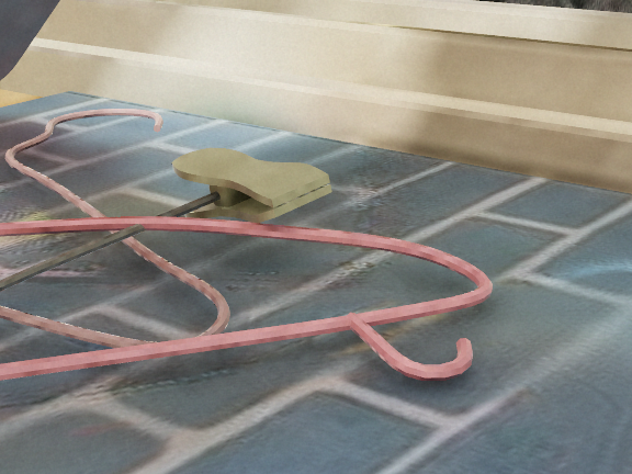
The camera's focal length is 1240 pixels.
<question>distance camera the pink wire hanger @ (448, 260)
Round it. Don't use digits.</question>
<answer>Thirty-two centimetres.</answer>
<question>What depth does the camera see the olive-green clothes hanger @ (263, 181) at? Round it. Don't use digits.</question>
<answer>Thirty-two centimetres.</answer>
<question>How far back from the lens is the spot at pixel (116, 254)? Round it. Don't use digits.</question>
<answer>Thirty-six centimetres.</answer>
